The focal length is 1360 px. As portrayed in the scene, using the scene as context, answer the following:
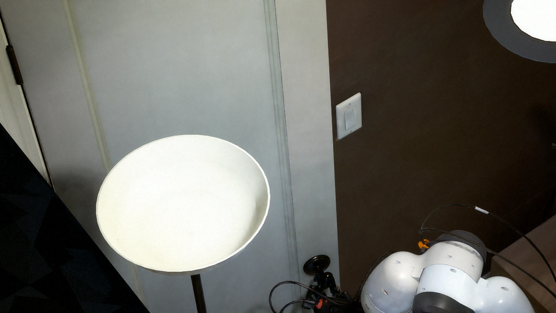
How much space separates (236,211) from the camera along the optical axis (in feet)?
7.435

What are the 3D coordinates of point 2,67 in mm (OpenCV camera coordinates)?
(-492, -159, 2423)

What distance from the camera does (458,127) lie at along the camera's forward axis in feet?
11.572

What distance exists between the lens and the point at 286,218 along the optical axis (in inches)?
121.14

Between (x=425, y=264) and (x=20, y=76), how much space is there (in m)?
0.856

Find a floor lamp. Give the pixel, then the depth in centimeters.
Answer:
(142,203), 228.5 centimeters

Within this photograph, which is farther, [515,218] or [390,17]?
[515,218]

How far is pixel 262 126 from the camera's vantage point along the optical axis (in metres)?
2.823

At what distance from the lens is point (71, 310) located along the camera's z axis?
67.37 inches

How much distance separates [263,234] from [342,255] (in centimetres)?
53.1

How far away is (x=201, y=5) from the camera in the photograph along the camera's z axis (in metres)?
2.517

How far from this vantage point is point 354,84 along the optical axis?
10.246 ft

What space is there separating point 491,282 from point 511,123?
1.143 metres

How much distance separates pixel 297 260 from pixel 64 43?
976 mm

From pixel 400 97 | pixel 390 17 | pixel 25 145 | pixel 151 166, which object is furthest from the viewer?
pixel 400 97

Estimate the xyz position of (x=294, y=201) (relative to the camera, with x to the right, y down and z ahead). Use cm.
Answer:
(3.7, 9.9, 302.8)

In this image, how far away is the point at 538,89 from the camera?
365.7 centimetres

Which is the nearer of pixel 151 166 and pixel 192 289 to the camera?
pixel 151 166
